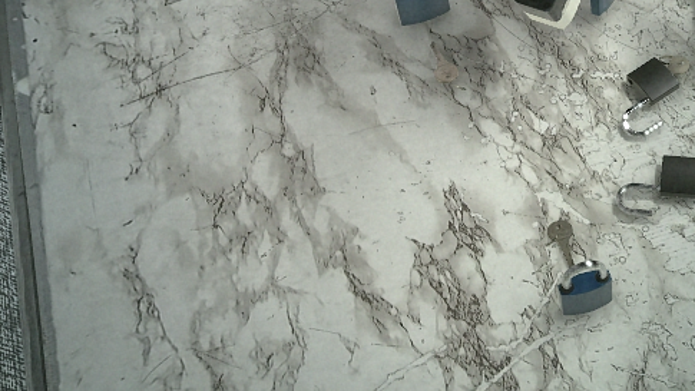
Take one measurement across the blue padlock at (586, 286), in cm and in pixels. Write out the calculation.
Actual span ≈ 3.8 cm
Endpoints: (559, 290), (611, 284)
Span in pixels = √((611 − 559)² + (290 − 284)²) = 52 px
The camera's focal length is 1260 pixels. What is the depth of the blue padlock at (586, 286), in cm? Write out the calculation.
Distance = focal length × actual span ÷ span in pixels = 1260 × 3.8 ÷ 52 = 92.1 cm
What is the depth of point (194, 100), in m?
1.054
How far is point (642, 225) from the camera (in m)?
0.942
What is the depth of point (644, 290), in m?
0.913
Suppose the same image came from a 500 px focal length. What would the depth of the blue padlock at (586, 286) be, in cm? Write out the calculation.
Distance = focal length × actual span ÷ span in pixels = 500 × 3.8 ÷ 52 = 36.5 cm
